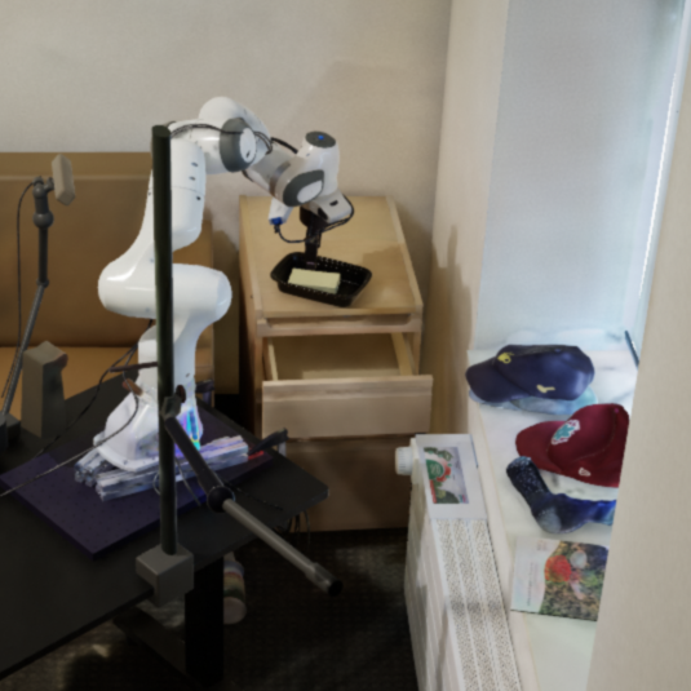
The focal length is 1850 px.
When you look at this picture and think about how far things are from the camera, which would you say is nearer, the black tray at column 355, row 278 or the grey-brown angular block at column 44, row 366?
a: the grey-brown angular block
b: the black tray
-> a: the grey-brown angular block
How far away does the dark blue cap at column 553, row 373 sit from the point where this was shot?
a: 3.87 m
b: 2.27 m
-> a: 3.87 m
please estimate depth for the point at column 45, row 584
a: 3.45 m
b: 1.71 m
-> a: 3.45 m
whats closer to the camera the point at column 384, row 348 or the point at column 658, row 225
a: the point at column 384, row 348
b: the point at column 658, row 225
-> b: the point at column 658, row 225
